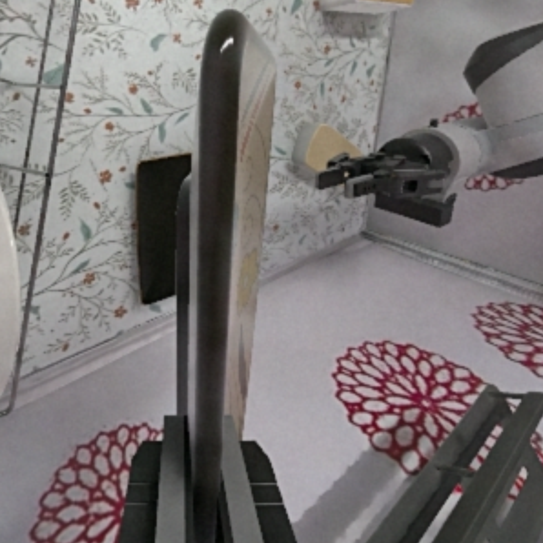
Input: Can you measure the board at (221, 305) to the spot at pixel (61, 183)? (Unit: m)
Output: Roughly 0.360 meters.
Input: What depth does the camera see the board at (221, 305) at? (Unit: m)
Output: I'd estimate 0.054 meters.
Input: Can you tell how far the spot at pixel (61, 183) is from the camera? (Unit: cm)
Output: It's roughly 31.3 centimeters from the lens.
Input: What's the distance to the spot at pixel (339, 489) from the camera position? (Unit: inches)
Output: It's about 17.3 inches away.
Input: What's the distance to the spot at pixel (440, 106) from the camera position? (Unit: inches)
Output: It's roughly 29.5 inches from the lens.
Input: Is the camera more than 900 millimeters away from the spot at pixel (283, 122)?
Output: nope
